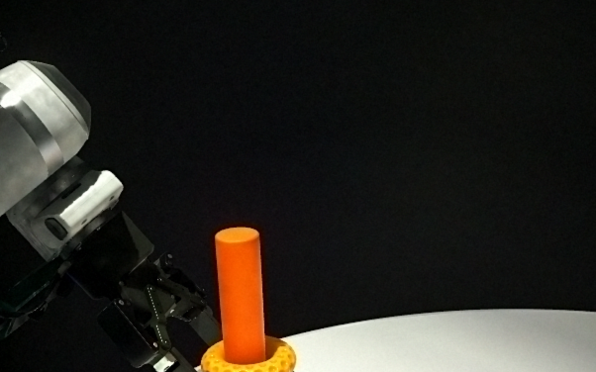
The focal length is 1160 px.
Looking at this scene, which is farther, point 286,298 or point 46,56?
point 46,56

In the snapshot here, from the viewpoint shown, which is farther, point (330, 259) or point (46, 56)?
point (46, 56)

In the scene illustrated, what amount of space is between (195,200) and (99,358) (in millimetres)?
459

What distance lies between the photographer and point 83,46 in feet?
7.22

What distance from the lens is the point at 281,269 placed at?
2.10m

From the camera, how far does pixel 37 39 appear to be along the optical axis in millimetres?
2255

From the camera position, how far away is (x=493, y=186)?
184.8 cm

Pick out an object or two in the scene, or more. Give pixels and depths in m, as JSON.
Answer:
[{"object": "orange ring stacker post", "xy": [247, 313], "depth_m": 1.055}, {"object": "yellow orange ring", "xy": [213, 357], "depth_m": 1.081}]

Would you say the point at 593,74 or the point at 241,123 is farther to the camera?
the point at 241,123

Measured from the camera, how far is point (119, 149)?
2.22m

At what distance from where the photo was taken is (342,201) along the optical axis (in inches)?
78.74

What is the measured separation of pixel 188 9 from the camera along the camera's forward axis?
205.7 cm

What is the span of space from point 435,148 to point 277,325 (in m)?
0.49

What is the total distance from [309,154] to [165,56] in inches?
13.07

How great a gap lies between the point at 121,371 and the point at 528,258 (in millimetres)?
937

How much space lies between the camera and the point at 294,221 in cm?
206.1

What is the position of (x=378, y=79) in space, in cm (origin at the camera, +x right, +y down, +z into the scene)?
(13.3, -17.5, 190.2)

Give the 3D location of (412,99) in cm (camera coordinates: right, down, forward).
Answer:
(18.6, -14.1, 188.0)
